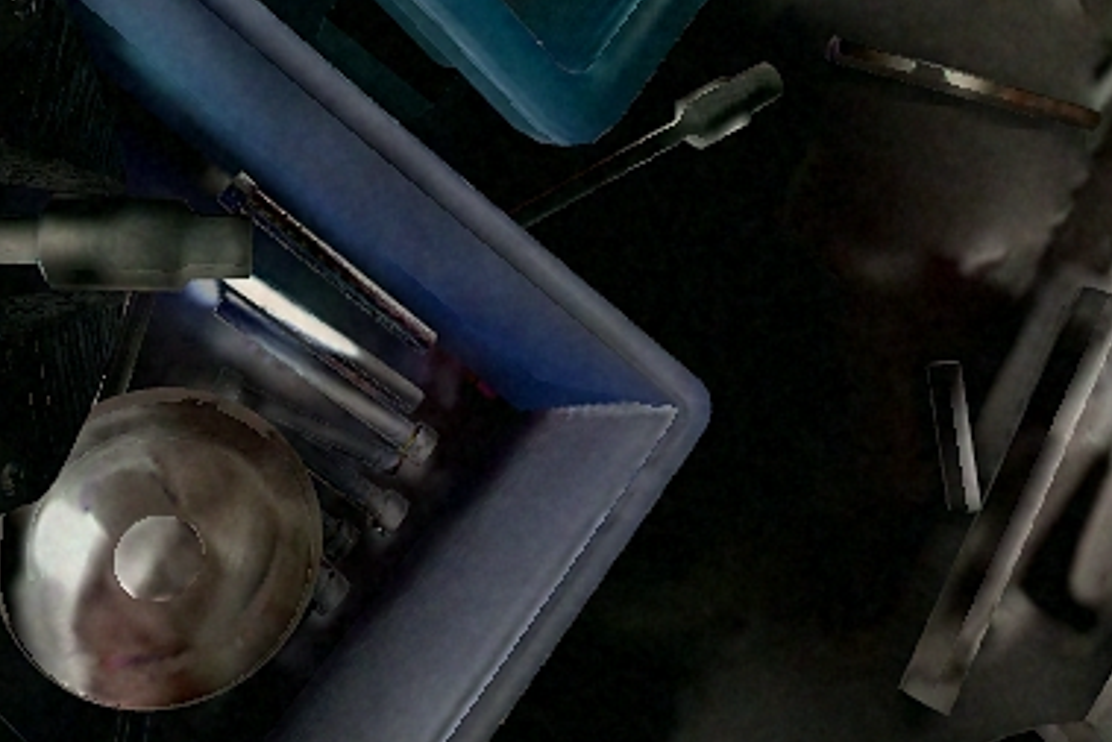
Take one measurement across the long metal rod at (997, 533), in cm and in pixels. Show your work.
Real size: about 14.4 cm
Edges: (922, 703), (1106, 293)
Size in the image = sqrt((1106 - 922)^2 + (703 - 293)^2) = 449 px
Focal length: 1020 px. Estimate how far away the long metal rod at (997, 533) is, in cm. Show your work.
Depth = focal length * real size / size in the image = 1020 * 14.4 / 449 = 32.7 cm
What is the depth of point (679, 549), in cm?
31.0
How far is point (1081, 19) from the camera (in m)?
0.356
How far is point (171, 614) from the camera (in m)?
0.238
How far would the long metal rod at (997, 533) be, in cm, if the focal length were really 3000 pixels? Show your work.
Depth = focal length * real size / size in the image = 3000 * 14.4 / 449 = 96.2 cm
